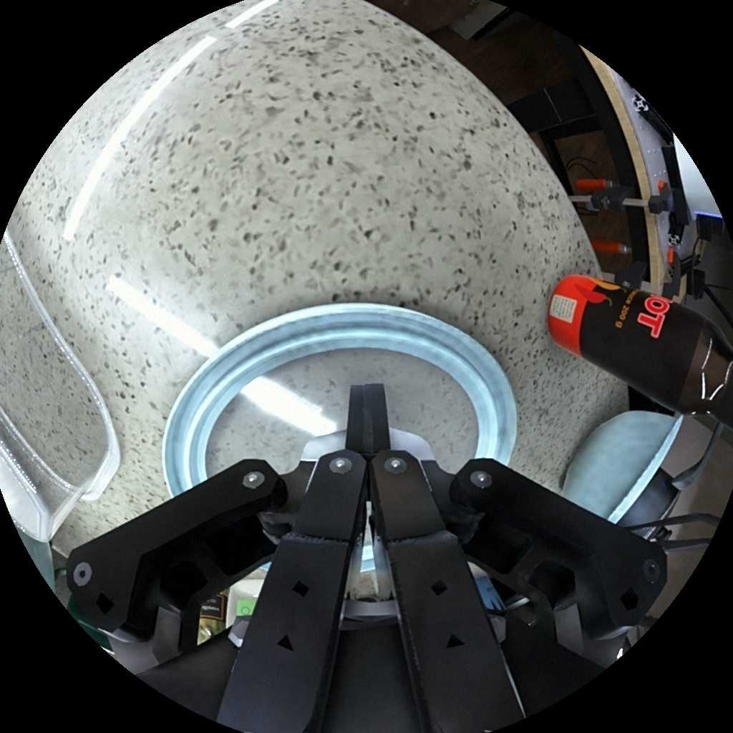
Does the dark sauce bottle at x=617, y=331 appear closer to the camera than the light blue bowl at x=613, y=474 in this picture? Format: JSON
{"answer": true}
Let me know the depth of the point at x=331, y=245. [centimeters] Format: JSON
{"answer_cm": 8.8}
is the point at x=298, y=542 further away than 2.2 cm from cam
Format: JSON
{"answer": true}
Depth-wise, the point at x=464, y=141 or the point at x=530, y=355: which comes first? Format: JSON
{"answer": "point at x=464, y=141"}
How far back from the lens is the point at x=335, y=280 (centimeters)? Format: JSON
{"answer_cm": 9.3}
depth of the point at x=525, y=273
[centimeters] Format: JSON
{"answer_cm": 11.0}
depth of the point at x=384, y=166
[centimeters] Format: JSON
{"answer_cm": 7.9}
